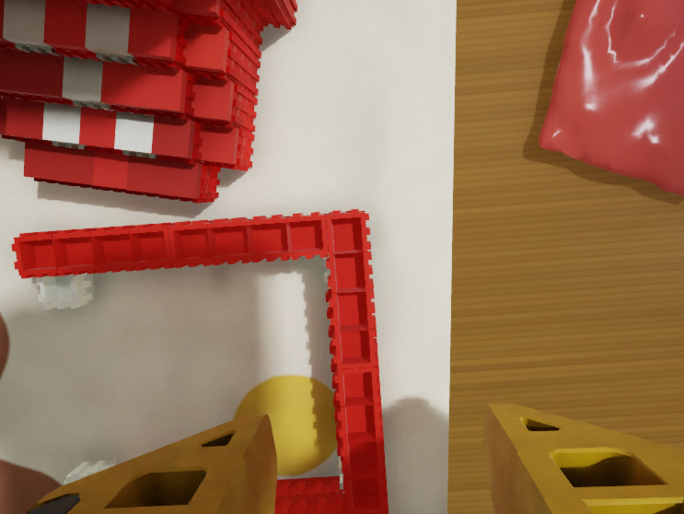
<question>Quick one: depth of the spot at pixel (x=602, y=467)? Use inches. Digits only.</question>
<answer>2.7</answer>
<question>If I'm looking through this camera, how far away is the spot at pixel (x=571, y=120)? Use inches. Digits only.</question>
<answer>13.4</answer>
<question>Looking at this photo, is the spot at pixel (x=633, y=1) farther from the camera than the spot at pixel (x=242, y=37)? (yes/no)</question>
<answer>yes</answer>
